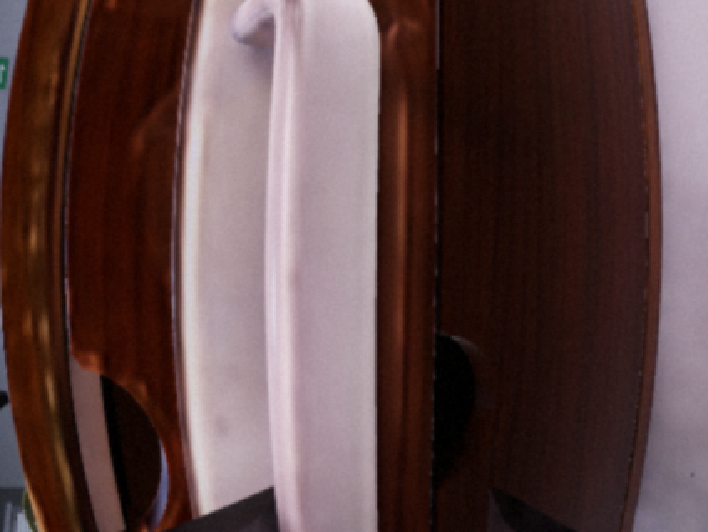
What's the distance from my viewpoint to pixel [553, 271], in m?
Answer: It's about 0.140 meters away.
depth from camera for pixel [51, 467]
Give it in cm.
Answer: Estimated at 8.0 centimeters.
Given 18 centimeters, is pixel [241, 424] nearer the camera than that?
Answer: Yes
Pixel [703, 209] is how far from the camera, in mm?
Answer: Depth: 156 millimeters.
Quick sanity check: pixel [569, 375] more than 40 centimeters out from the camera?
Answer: No
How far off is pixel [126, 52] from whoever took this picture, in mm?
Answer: Depth: 81 millimeters.
